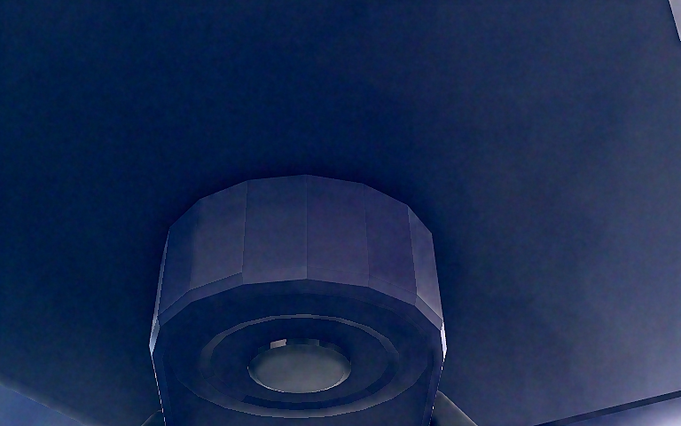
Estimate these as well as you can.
Who's farther from the camera here, pixel (354, 307) or pixel (468, 312)?
Answer: pixel (468, 312)
Tell me how far into the scene pixel (278, 9) sits, measured from the camera. Use mm. Digits only.
Answer: 63
Please tell me the depth of pixel (450, 26) as seen from the camera. Use mm. Digits only.
Answer: 65
What distance is there between pixel (354, 307) and pixel (450, 26) in mm? Digits only.
Answer: 27
